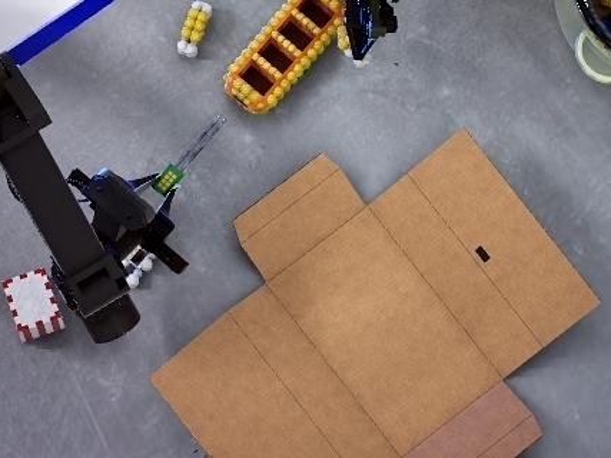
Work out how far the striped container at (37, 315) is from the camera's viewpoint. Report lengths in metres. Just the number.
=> 3.32
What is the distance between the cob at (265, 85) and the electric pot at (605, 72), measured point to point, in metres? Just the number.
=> 0.41
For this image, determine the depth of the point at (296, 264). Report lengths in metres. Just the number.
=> 3.44
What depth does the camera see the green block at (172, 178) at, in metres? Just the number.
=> 3.39
